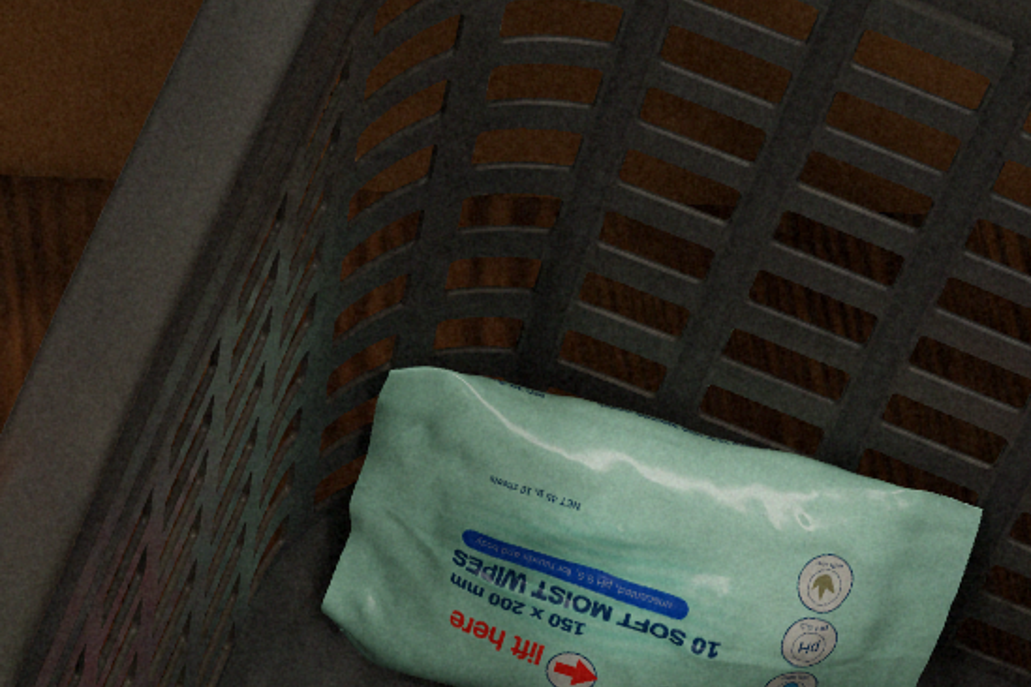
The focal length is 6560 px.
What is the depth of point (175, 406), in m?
1.20
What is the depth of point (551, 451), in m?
1.39
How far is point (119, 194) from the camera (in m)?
1.19
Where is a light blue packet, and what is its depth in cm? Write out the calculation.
Position in the image: (800, 573)
Edges: (351, 501), (931, 653)
Apparent size = √((931 - 351)² + (653 - 501)²) = 600 px
Actual size ≈ 13.0 cm
Depth = focal length × actual size / apparent size = 6560 × 13.0 / 600 = 142.1 cm
